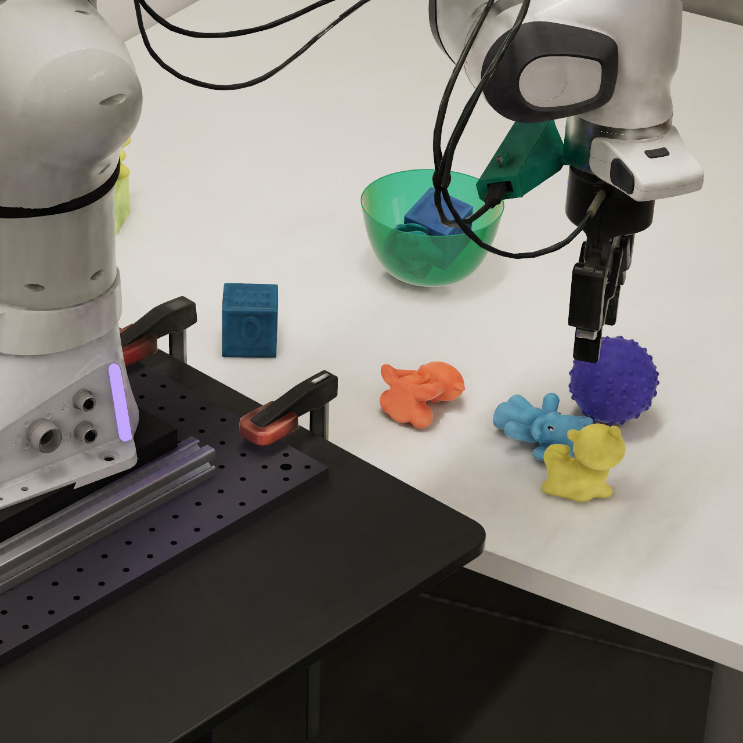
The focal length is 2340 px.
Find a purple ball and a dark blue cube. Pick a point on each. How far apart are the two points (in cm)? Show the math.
Purple ball: pixel (604, 383), depth ≈ 219.8 cm
Dark blue cube: pixel (242, 315), depth ≈ 230.6 cm
Difference in the image plane ≈ 35.2 cm
Depth difference = 230.6 - 219.8 = 10.8 cm
Total distance = sqrt(difference in the image plane^2 + depth difference^2) = sqrt(35.2^2 + 10.8^2) = 36.8 cm
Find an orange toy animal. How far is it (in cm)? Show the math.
Pixel: (403, 404)
Edge pixels: (380, 397), (462, 392)
Apparent span = sqrt((462 - 380)^2 + (397 - 392)^2) = 82 px
Real span ≈ 8.0 cm
Distance from the camera = focal length * real span / apparent span = 2340 * 8.0 / 82 = 228.3 cm
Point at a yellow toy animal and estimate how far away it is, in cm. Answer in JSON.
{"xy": [581, 480], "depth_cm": 212.3}
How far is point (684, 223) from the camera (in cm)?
260.6
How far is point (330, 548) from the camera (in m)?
1.89
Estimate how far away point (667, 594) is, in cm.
202.2
